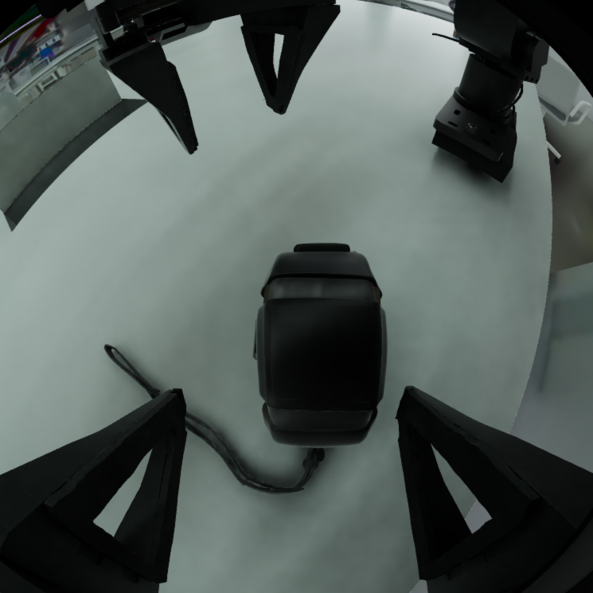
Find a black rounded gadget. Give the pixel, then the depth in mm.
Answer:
(336,360), 81 mm

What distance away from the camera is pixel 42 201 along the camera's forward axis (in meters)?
0.262

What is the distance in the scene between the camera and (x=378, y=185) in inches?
8.85

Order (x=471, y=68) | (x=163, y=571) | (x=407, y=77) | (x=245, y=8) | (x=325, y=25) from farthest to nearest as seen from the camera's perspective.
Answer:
(x=407, y=77), (x=471, y=68), (x=325, y=25), (x=245, y=8), (x=163, y=571)

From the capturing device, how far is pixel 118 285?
0.639 feet

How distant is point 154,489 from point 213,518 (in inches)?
3.66

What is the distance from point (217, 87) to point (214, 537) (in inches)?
20.08

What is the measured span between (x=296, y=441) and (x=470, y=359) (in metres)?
0.135

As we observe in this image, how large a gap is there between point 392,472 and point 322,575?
0.080m

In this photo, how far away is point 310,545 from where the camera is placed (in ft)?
0.387

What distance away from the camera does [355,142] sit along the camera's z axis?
252 millimetres

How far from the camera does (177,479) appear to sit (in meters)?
0.075

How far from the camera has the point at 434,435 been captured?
2.53 inches

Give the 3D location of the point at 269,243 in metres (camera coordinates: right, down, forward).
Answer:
(-0.019, -0.039, 0.202)

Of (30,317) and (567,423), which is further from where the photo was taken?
(30,317)

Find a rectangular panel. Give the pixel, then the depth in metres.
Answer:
(48, 129), 0.285 metres

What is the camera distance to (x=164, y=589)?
0.325ft

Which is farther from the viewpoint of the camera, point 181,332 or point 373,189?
point 373,189

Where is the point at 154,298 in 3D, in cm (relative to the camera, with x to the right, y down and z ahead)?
(-10.3, 0.0, 18.8)
